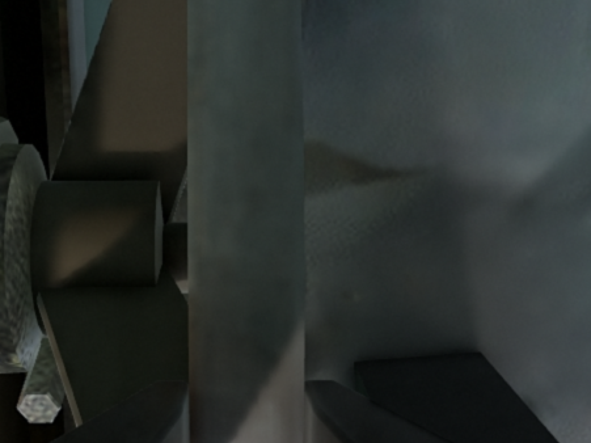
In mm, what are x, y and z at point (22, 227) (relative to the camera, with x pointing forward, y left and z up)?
(209, 70, -1)

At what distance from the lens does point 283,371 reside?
9.7 cm

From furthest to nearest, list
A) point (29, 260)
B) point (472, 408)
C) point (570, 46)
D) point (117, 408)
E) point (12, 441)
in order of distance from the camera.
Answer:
1. point (570, 46)
2. point (472, 408)
3. point (12, 441)
4. point (29, 260)
5. point (117, 408)

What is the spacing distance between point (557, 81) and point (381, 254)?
248 mm

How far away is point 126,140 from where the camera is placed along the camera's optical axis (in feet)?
0.75

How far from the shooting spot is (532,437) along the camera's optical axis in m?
0.73

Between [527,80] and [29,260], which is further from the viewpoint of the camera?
[527,80]

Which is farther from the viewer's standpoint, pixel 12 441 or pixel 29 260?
pixel 12 441

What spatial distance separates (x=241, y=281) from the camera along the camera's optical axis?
0.10 meters

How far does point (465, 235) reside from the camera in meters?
0.91

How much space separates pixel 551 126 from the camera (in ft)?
2.93

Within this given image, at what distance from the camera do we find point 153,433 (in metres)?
0.08

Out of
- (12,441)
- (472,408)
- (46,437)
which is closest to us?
(12,441)

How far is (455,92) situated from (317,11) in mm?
163

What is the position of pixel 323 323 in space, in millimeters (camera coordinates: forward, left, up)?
(913, -30, -111)

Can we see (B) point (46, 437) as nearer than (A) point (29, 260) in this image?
No

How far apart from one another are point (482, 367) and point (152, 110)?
72.5 centimetres

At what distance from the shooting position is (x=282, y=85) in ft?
0.33

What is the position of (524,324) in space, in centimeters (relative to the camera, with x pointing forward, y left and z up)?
(93.5, -25.1, -11.4)

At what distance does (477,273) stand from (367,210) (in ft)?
0.46

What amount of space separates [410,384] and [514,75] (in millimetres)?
331

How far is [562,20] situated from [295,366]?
33.35 inches

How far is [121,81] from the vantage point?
230mm
